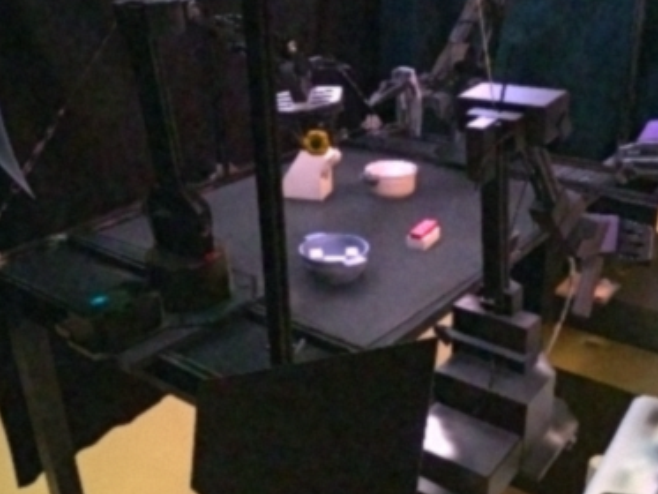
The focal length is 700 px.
Operator: Pixel (343, 468) or the round container near (380, 179), which one's closer?
Robot: pixel (343, 468)
Operator: Estimate how far from the lens the pot near (318, 274) is. (in meters)
Robot: 1.2
Operator: I need the actual distance from the pot near (318, 274) to the round container near (380, 179), not the on-screen one. (in meters)
Robot: 0.4
